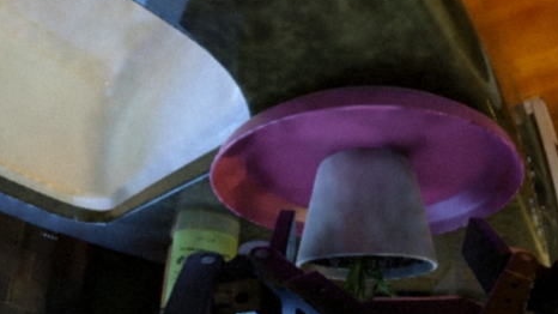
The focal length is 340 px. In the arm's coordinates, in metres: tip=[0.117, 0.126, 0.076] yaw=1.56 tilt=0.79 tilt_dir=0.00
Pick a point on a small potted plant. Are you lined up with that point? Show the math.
Small potted plant: at (351, 185)
Where the gripper would land if it went straight down: (377, 151)
Error right in the image ≈ -0.015 m
Error up in the image ≈ 0.009 m, ignoring height (the point only appears below the landing spot because of the viewpoint)
Image right, in the arm's axes = (cos(yaw), sin(yaw)) = (cos(1.56), sin(1.56)) = (0.011, 1.000)
Image up, in the arm's axes = (-sin(yaw), cos(yaw)) = (-1.000, 0.011)
Move = error right × image right + error up × image up = -0.015 × (0.011, 1.000) + 0.009 × (-1.000, 0.011) = (-0.009, -0.015) m
Goal = tip + move = (0.117, 0.126) + (-0.009, -0.015) = (0.108, 0.111) m
Length of the move = √((-0.009)² + (-0.015)²) = 0.017 m
Lined up (within 0.02 m)? 0.017 < 0.02, so yes
